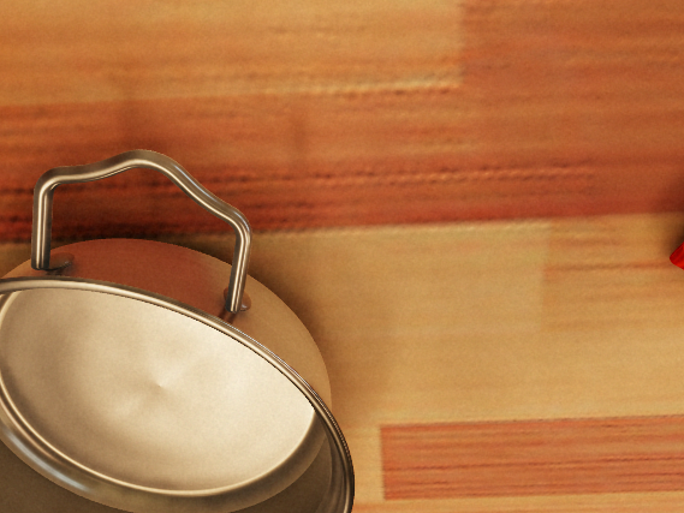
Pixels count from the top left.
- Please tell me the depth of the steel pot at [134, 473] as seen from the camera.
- 7 inches
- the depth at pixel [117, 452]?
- 6 inches
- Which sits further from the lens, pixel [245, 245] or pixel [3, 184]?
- pixel [3, 184]
